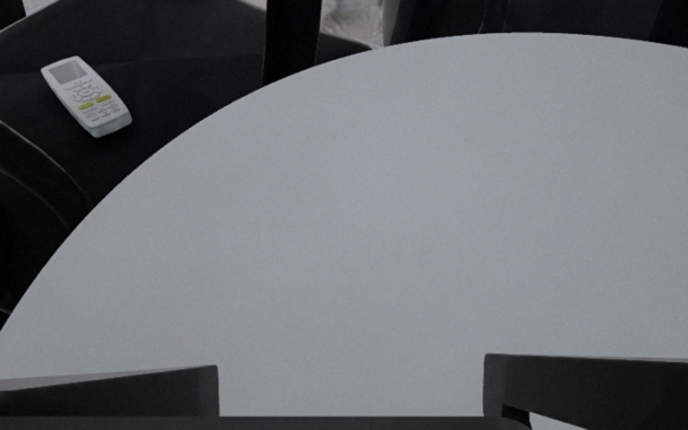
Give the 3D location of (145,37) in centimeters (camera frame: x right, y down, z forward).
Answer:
(-27.4, -24.6, 74.0)

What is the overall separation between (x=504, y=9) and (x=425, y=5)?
0.578 ft

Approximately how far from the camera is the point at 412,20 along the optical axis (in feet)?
2.590

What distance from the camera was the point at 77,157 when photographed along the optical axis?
568mm

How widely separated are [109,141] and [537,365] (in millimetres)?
584

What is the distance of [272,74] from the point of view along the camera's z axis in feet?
1.625

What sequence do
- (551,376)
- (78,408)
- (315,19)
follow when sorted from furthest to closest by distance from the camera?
1. (315,19)
2. (551,376)
3. (78,408)

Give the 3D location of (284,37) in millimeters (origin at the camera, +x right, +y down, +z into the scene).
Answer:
(-52, -156, 471)

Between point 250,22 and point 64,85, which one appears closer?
point 64,85

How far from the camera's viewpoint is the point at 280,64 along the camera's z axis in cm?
48.6

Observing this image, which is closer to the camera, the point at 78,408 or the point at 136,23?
the point at 78,408

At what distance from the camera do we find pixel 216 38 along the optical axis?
0.751 m

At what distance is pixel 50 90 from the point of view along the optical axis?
0.656 metres

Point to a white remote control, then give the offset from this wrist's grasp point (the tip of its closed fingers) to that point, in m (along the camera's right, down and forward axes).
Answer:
(60,75), offset (-0.333, -0.203, 0.500)

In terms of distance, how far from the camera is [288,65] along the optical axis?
488 millimetres

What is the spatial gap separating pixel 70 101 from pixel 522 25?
599 mm

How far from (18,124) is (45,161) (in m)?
0.267

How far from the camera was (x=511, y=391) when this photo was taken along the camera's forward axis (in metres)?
0.104
